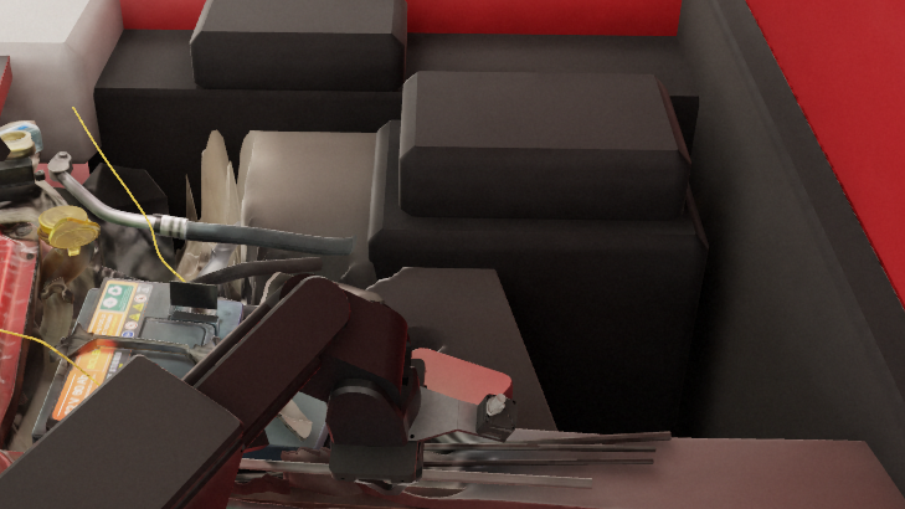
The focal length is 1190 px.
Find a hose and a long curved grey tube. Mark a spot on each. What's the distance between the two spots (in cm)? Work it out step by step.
Hose: pixel (304, 247), depth ≈ 147.1 cm
Long curved grey tube: pixel (289, 263), depth ≈ 142.7 cm
Offset in the image plane ≈ 2.5 cm
Depth offset = 147.1 − 142.7 = 4.4 cm
Total distance = √(offset in the image plane² + depth offset²) = √(2.5² + 4.4²) = 5.1 cm
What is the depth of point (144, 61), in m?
1.873
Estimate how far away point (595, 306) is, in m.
1.563
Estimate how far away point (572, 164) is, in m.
1.491
